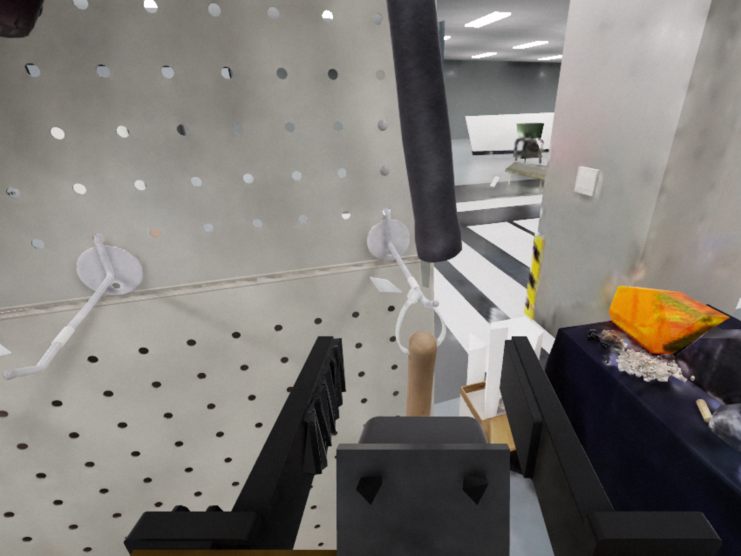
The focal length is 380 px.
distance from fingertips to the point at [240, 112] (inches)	7.1
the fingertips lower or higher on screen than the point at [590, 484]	higher
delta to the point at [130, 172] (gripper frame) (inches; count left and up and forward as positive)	6.5, 2.7, 3.4
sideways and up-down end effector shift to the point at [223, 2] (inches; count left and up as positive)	4.1, 6.0
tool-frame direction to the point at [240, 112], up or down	up
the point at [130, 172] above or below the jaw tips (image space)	above
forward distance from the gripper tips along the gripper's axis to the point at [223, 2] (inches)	4.2
